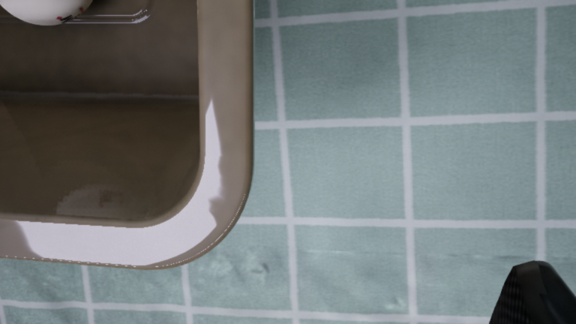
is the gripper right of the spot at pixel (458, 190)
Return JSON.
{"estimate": false}
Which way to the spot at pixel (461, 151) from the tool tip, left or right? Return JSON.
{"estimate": "right"}
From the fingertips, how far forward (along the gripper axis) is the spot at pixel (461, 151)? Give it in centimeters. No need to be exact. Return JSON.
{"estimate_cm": 13}
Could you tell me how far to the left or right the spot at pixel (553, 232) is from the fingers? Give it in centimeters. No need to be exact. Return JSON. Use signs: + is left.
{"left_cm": -10}
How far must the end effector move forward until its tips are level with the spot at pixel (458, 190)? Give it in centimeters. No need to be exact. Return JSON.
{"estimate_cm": 12}
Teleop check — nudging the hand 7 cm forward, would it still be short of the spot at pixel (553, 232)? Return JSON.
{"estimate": true}
